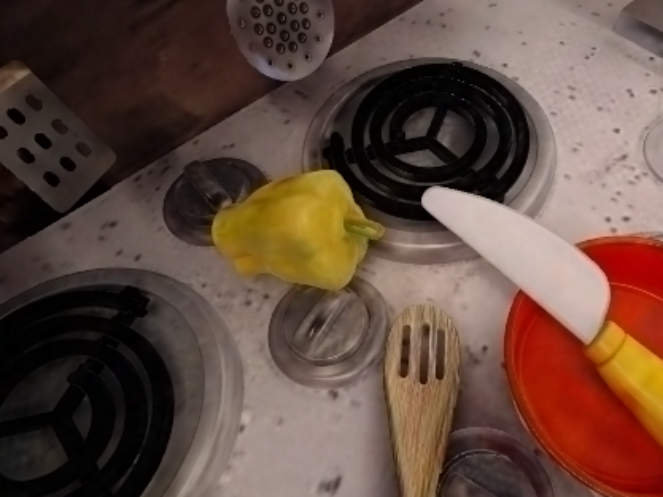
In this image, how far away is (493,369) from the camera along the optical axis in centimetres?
17.7

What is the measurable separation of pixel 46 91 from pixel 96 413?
0.377 ft

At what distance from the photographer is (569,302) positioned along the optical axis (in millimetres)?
137

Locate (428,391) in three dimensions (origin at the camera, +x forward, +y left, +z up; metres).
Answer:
(0.170, -0.040, -0.057)

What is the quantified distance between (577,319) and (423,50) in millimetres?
212

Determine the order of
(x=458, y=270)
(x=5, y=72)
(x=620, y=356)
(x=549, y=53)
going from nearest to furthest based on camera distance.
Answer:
(x=620, y=356)
(x=5, y=72)
(x=458, y=270)
(x=549, y=53)

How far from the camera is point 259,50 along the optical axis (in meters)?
0.194

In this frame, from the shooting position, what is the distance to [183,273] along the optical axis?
0.236 m

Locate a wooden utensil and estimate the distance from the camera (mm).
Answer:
[412, 416], 165 mm

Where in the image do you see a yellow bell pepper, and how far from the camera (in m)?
(290,210), 0.173 m

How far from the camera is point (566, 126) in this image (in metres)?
0.232

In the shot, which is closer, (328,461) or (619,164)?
(328,461)

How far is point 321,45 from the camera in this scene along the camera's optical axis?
206 mm

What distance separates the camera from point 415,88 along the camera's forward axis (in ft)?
0.800

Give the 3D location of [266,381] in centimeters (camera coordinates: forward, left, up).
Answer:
(19.9, 2.5, -5.7)

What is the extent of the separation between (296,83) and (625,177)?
19.9 cm

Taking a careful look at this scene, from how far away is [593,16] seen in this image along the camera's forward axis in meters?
0.271

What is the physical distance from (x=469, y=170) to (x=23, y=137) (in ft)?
0.564

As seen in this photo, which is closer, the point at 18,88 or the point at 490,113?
the point at 18,88

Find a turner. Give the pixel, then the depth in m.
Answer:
(86, 172), 0.190 m
